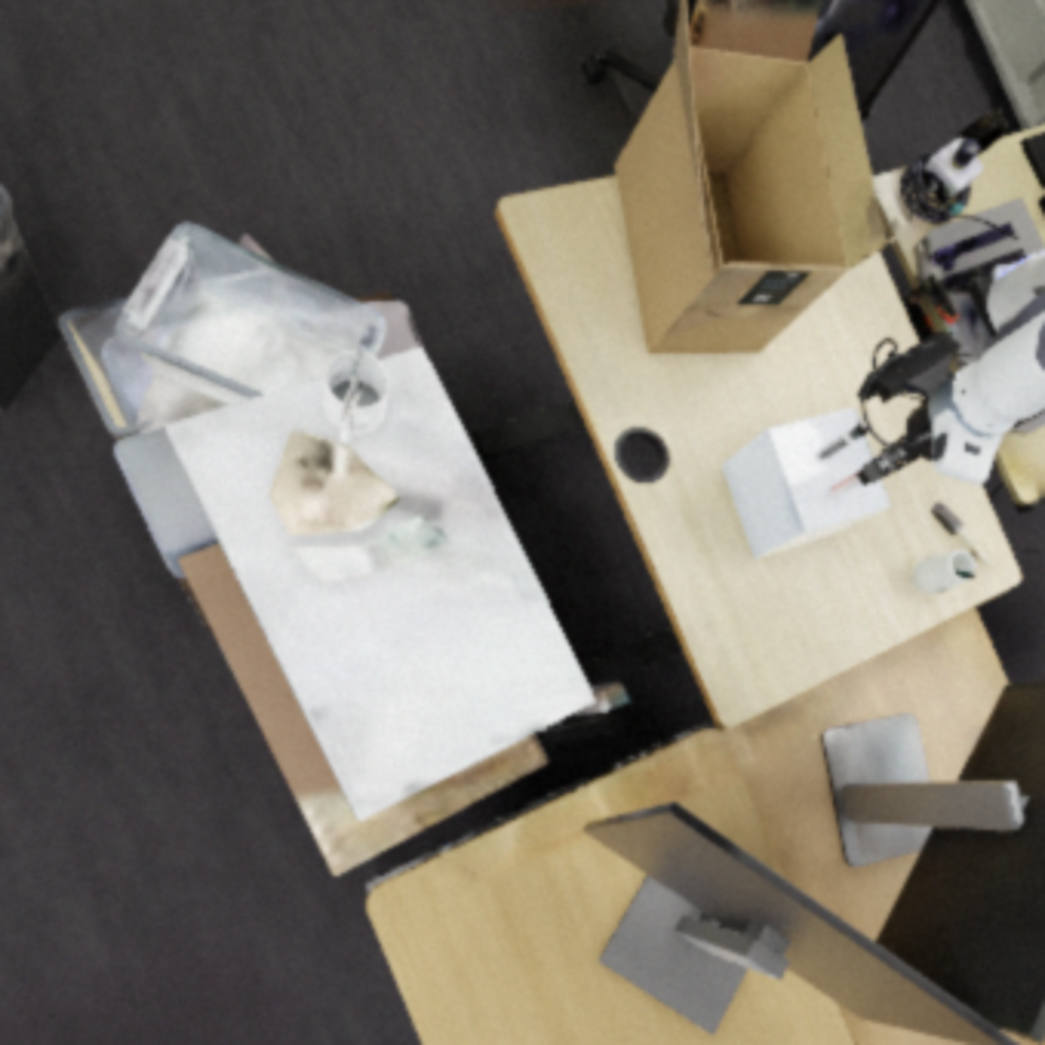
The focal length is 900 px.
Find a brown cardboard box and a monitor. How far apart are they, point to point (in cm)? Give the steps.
Brown cardboard box: pixel (708, 210), depth ~ 122.8 cm
Monitor: pixel (978, 877), depth ~ 118.2 cm
Gap across the image ~ 96.6 cm
Depth gap = 122.8 - 118.2 = 4.6 cm
Total distance = sqrt(gap across the image**2 + depth gap**2) = sqrt(96.6**2 + 4.6**2) = 96.7 cm
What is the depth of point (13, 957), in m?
1.69
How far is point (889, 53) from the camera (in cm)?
201.2
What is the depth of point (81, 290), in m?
1.92
